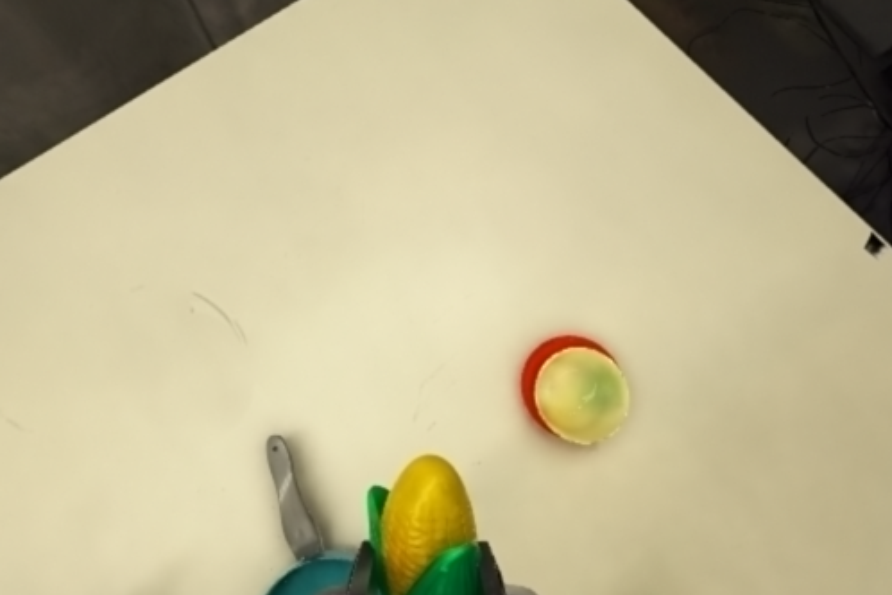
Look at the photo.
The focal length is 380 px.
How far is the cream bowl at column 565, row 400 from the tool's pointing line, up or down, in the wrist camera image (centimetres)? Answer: Up: 3.5 cm.
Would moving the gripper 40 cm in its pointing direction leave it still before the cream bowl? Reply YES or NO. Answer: NO.
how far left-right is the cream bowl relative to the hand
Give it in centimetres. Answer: Right: 13.4 cm.
